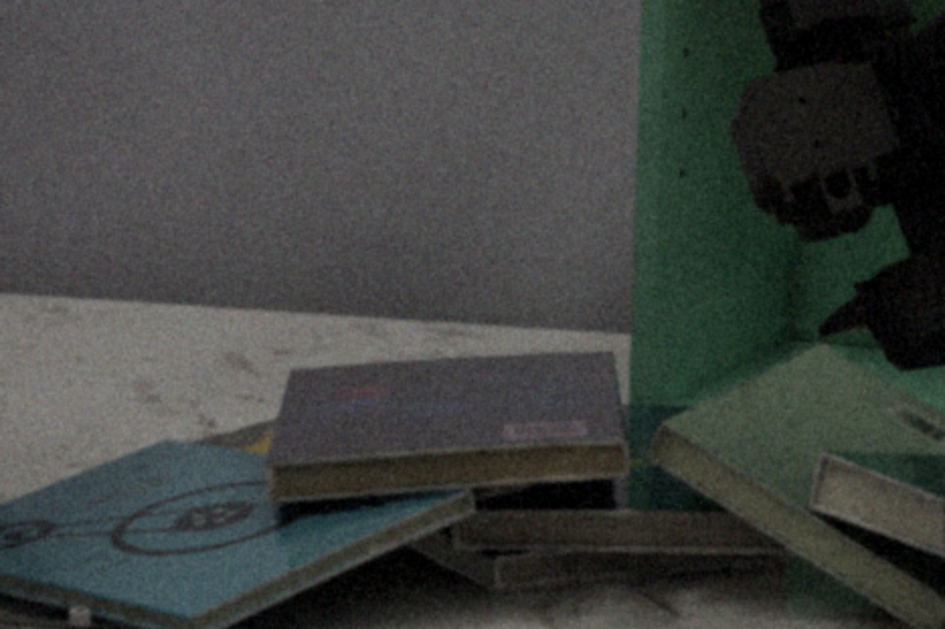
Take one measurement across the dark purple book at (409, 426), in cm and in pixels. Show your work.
Actual size ≈ 15.2 cm
Edges: (271, 437), (622, 411)
Size in the image = √((622 - 271)² + (437 - 411)²) = 352 px
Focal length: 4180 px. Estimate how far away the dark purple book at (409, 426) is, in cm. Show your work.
Depth = focal length × actual size / size in the image = 4180 × 15.2 / 352 = 180.5 cm
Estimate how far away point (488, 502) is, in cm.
182.1
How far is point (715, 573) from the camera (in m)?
1.86
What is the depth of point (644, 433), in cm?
196.0
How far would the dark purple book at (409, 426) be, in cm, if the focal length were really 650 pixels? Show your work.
Depth = focal length × actual size / size in the image = 650 × 15.2 / 352 = 28.1 cm
